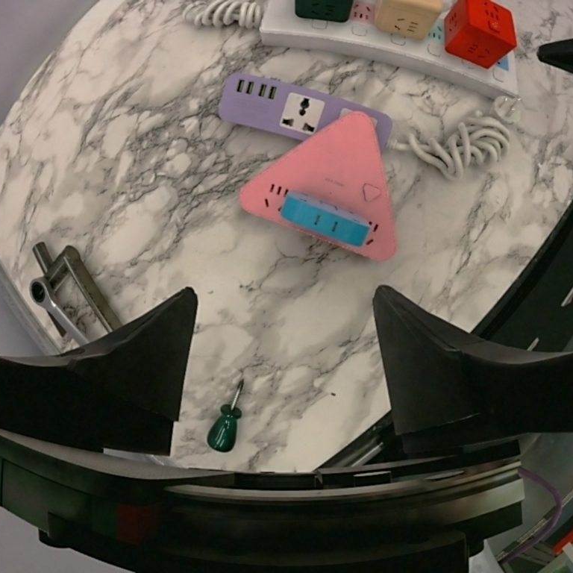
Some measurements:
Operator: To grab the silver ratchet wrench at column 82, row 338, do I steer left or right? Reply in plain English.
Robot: The answer is left.
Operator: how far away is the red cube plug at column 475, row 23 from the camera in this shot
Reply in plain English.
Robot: 18.3 centimeters from the camera.
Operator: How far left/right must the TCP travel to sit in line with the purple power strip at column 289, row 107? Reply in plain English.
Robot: Looks like 0.1 centimeters right.
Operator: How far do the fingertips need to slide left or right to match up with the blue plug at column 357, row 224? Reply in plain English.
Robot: Probably 4.7 centimeters right.
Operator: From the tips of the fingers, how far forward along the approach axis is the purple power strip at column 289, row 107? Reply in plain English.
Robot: The purple power strip at column 289, row 107: 18.8 centimeters.
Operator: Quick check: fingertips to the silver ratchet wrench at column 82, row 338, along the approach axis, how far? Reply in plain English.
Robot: Something like 3.3 centimeters.
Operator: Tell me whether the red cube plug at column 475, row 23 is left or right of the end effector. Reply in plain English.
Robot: Right, no doubt.
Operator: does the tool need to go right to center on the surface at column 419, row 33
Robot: yes
